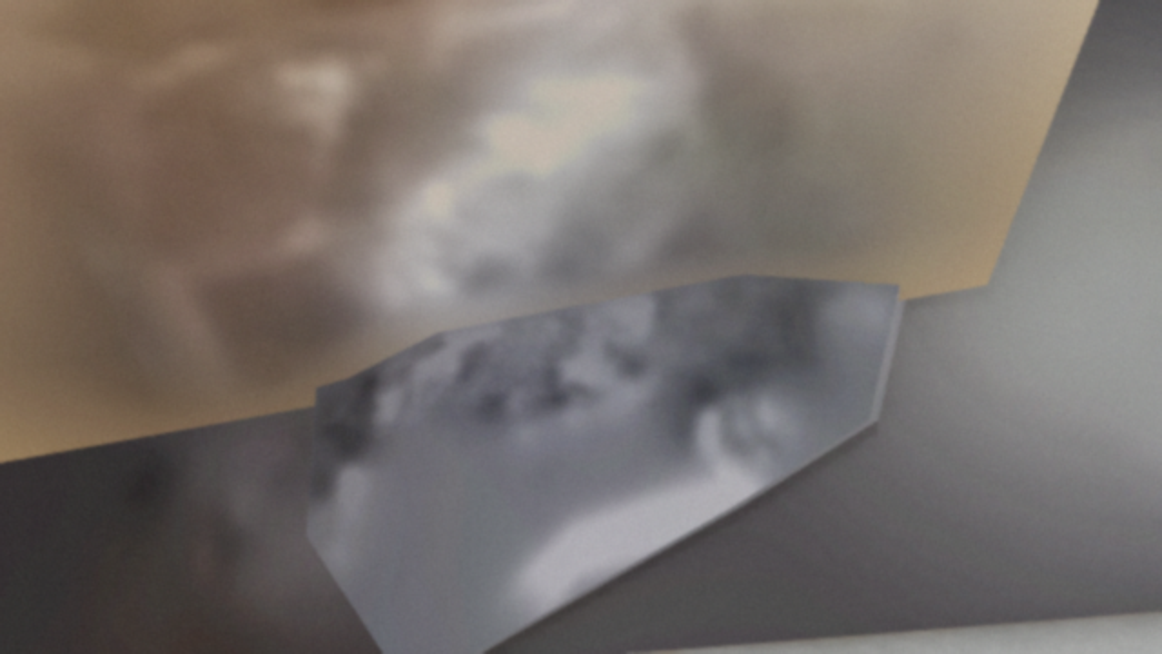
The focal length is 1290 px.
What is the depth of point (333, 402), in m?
0.64
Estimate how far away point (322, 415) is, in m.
0.63
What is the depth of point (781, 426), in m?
0.62
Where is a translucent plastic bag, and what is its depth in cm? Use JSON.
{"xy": [498, 489], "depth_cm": 60.1}
